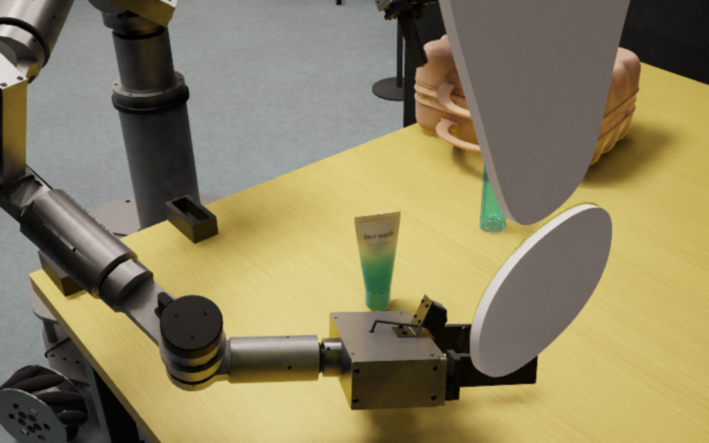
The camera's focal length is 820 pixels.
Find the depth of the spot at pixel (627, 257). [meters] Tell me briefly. 1.055 m.
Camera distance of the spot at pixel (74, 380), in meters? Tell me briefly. About 1.709 m from the camera.
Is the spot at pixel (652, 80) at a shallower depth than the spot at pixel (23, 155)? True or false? False
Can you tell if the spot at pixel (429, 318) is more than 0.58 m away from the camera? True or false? True
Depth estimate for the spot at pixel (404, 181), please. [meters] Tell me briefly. Close to 1.225 m.
